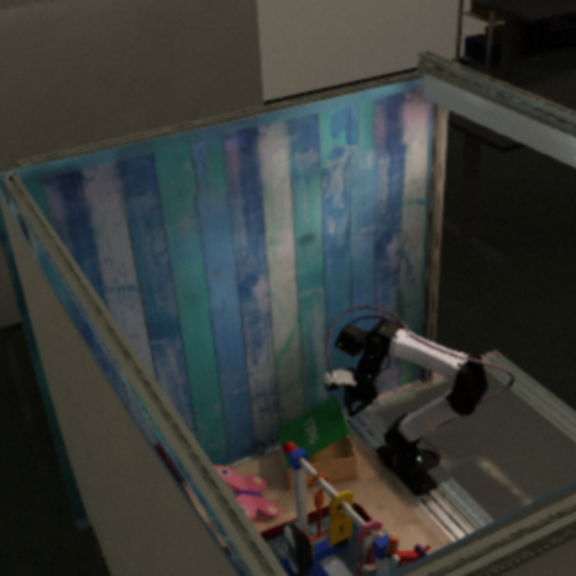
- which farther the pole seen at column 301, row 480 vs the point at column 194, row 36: the point at column 194, row 36
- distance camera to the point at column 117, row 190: 1.90 m
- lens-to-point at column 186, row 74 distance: 2.99 m
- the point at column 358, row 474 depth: 2.29 m
